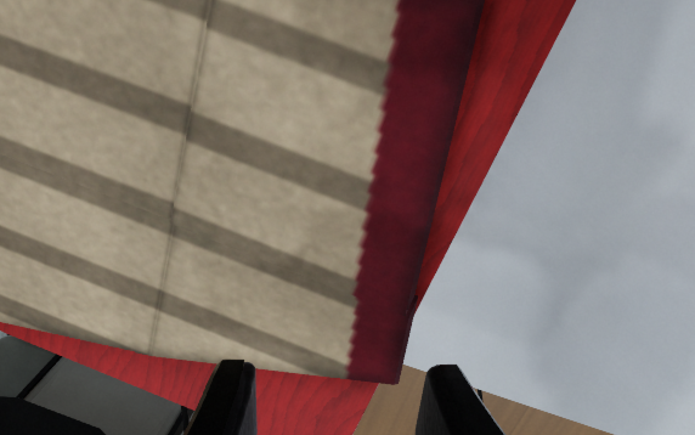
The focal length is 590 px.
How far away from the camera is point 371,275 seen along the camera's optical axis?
0.478ft

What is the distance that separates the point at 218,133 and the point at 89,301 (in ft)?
0.233

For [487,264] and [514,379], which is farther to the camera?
[514,379]

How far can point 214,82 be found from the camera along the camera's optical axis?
0.431ft

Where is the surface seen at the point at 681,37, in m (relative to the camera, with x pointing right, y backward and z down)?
(0.108, -0.210, -0.058)

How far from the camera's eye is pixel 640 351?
0.867 ft

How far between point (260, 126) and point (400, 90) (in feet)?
0.104

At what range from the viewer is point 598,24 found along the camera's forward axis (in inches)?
8.38

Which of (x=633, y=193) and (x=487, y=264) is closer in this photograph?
(x=633, y=193)

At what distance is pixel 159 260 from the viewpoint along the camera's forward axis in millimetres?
156

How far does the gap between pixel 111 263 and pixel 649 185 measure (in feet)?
0.633

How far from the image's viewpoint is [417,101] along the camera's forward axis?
0.125 m

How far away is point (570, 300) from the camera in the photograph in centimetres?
26.0

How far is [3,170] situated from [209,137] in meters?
0.062

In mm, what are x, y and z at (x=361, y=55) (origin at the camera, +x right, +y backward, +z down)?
(2, -123, -32)

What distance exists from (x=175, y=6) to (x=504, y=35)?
0.219 feet

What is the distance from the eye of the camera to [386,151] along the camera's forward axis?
13.1 cm

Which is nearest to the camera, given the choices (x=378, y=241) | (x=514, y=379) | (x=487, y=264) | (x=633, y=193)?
(x=378, y=241)

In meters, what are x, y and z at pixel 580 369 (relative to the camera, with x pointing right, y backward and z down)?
(0.105, -0.274, 0.070)

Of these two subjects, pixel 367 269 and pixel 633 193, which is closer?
pixel 367 269

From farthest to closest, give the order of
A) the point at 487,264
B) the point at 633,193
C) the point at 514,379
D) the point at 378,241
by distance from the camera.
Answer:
the point at 514,379
the point at 487,264
the point at 633,193
the point at 378,241

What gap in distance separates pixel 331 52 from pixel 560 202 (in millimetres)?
148

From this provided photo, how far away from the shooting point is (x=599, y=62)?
0.715ft
